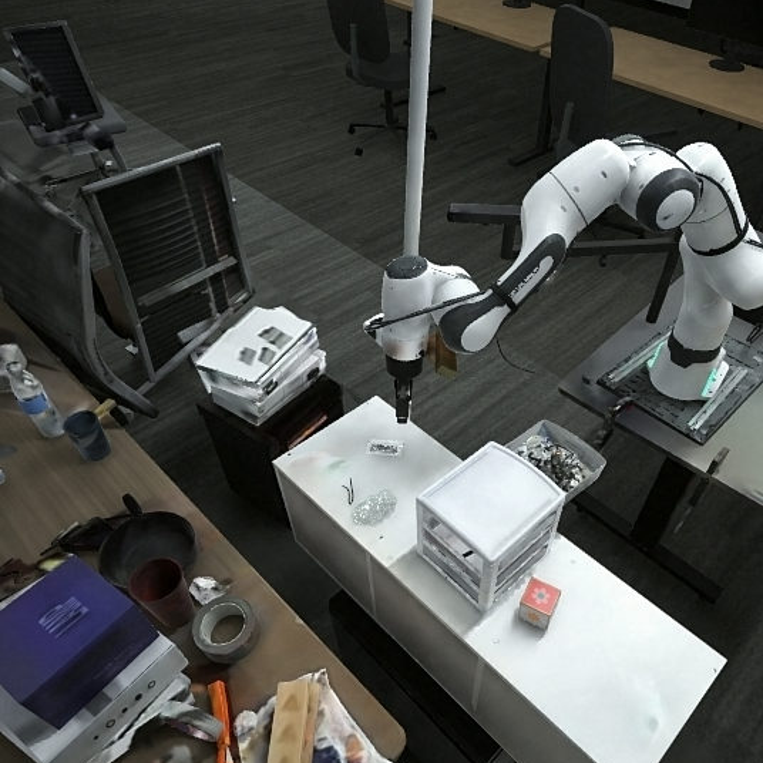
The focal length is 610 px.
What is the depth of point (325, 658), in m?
1.095
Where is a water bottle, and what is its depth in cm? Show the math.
Location: (41, 414)
Edges: (10, 362), (57, 436)
Apparent size = √((57 - 10)² + (436 - 362)²) = 88 px
True size ≈ 19.9 cm
Distance = focal length × true size / apparent size = 610 × 19.9 / 88 = 137.9 cm
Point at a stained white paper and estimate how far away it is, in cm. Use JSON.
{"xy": [338, 760], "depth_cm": 98.1}
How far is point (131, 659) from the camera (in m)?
0.925
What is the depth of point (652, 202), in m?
0.991
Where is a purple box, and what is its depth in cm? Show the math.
Location: (77, 629)
Edges: (21, 595), (106, 685)
Apparent size = √((106 - 21)² + (685 - 595)²) = 124 px
True size ≈ 18.1 cm
Distance = focal length × true size / apparent size = 610 × 18.1 / 124 = 89.0 cm
